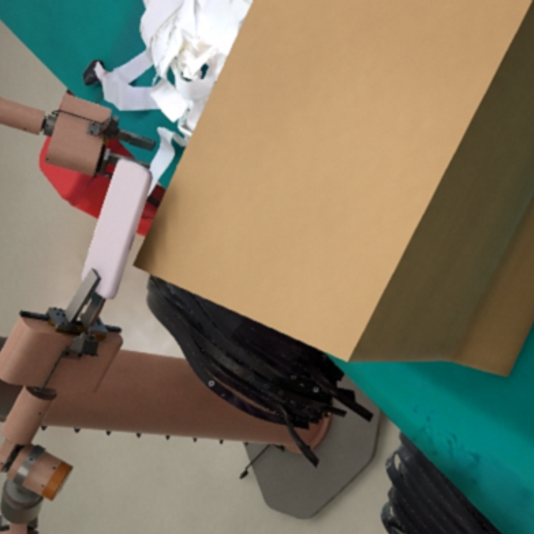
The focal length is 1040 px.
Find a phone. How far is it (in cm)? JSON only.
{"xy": [104, 250], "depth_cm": 133.6}
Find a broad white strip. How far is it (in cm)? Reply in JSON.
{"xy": [155, 11], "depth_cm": 193.3}
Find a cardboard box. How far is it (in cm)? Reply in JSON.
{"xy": [459, 172], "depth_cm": 105.4}
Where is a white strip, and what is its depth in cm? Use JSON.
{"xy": [165, 101], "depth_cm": 194.9}
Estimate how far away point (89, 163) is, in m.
1.765
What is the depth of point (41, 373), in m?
1.345
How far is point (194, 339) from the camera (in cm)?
197.0
